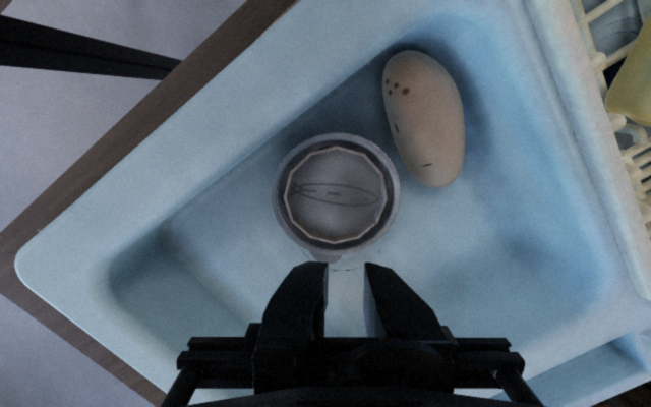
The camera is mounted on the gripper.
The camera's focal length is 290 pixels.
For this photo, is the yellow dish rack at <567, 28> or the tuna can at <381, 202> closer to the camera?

The yellow dish rack.

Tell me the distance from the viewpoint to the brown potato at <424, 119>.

Roughly 13.2 centimetres.

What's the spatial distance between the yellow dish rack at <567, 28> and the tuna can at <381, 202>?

Roughly 9.4 centimetres.

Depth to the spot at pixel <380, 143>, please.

Roughly 16.9 centimetres.

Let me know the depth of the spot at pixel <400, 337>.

Roughly 7.9 centimetres.

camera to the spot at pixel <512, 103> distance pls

Roughly 11.9 centimetres.

